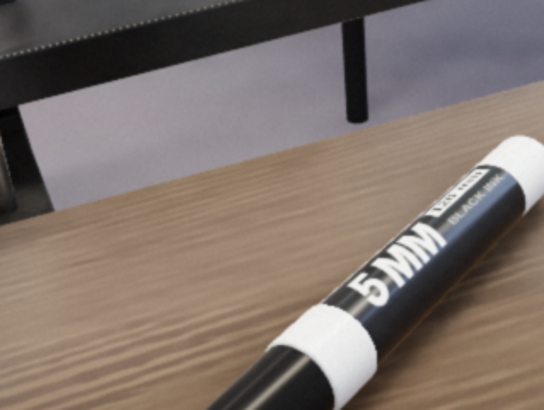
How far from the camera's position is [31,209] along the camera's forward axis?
29.0 cm

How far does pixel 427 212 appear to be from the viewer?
235mm

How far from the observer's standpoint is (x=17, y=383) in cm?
22.2

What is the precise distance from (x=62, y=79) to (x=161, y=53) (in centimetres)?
3.0

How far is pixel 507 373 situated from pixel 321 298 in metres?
0.046

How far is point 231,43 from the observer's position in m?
0.314

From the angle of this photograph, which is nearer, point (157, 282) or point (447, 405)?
point (447, 405)

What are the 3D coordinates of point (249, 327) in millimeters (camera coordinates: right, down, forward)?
(-5, 27, 232)

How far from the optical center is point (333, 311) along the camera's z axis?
8.09 inches

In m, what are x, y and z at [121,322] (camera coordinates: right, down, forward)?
(-0.034, 0.026, 0.237)

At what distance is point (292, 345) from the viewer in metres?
0.199

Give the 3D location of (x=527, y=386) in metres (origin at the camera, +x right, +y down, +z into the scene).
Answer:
(0.050, 0.036, 0.209)

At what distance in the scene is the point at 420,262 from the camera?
22.0 cm

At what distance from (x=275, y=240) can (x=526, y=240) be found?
0.198 feet

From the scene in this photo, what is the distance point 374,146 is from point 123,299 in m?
0.090

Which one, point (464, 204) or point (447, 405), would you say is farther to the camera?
point (464, 204)

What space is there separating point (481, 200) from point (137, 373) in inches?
3.37

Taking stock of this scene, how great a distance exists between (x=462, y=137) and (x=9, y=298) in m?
0.132

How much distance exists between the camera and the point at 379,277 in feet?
0.704

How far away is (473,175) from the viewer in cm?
24.6
